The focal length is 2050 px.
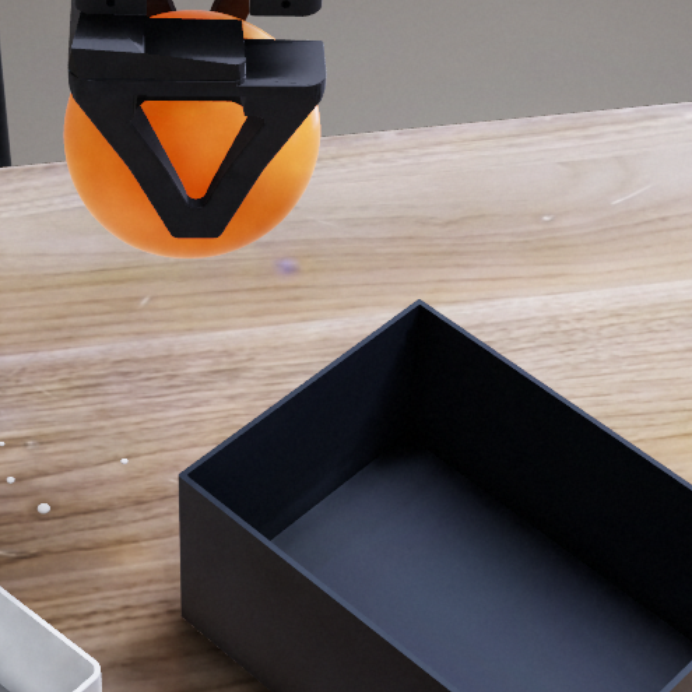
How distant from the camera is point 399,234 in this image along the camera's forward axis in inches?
32.85

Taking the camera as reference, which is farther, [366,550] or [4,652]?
[366,550]

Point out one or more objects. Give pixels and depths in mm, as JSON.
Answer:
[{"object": "black box", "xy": [469, 583], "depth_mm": 702}]

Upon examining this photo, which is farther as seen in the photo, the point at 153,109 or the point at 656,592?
the point at 656,592

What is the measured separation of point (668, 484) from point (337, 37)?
1736mm

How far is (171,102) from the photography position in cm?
58.7

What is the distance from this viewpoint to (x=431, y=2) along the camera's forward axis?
2.40 m

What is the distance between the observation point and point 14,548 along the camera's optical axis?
28.09 inches

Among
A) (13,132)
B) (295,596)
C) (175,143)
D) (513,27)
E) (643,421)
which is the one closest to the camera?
(175,143)

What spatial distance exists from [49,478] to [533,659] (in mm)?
186

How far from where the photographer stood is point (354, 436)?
0.72 meters

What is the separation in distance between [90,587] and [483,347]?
0.16 m

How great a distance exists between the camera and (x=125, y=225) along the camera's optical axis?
607 millimetres

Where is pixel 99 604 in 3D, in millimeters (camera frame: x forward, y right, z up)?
(699, -84, -88)

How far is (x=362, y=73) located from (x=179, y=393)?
1564mm

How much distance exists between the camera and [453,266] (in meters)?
0.82

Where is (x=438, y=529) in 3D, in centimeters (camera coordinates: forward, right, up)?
(71.8, 3.2, -6.4)

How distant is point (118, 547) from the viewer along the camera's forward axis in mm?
716
